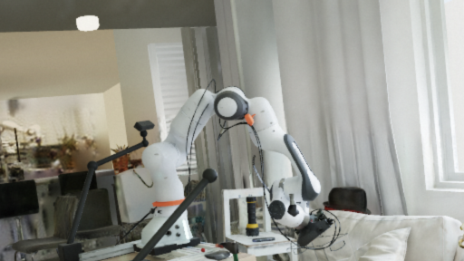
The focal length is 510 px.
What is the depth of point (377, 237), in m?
2.07
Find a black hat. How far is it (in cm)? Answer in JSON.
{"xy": [346, 195], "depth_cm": 252.9}
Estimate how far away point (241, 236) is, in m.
2.58
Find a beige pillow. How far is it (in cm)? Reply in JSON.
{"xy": [372, 259], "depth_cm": 194.1}
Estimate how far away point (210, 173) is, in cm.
168.5
